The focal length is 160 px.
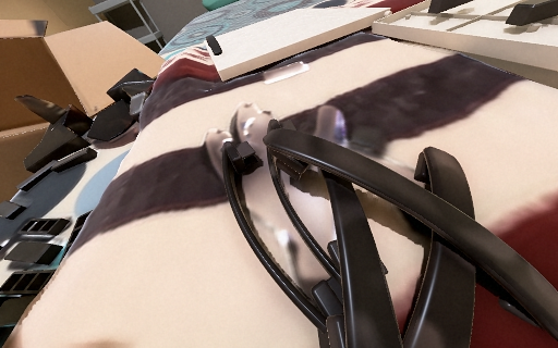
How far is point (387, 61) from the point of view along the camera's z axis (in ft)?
0.48

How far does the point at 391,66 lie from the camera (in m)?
0.14

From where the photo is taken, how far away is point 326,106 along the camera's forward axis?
131 mm

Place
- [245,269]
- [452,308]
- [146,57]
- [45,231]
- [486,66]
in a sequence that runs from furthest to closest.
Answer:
[146,57] → [45,231] → [486,66] → [245,269] → [452,308]

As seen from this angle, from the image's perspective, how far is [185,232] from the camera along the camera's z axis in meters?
0.08

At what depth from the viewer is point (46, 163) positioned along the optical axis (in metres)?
0.21

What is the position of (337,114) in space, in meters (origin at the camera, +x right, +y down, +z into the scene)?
(0.044, -0.045, 0.123)

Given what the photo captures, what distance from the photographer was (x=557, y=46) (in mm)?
95

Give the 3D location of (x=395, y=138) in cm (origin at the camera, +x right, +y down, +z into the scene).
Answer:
(7.0, -2.1, 9.8)

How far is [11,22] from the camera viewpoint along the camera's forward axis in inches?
20.85

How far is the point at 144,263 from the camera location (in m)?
0.07

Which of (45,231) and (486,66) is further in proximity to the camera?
(45,231)

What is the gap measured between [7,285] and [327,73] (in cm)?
29.9

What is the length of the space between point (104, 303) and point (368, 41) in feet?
0.92

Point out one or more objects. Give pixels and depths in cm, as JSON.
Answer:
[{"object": "white flat panel", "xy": [312, 23], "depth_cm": 25.4}]

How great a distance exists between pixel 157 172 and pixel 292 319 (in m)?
0.13

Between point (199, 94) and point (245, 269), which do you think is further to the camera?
point (199, 94)

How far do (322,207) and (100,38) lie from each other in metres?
0.81
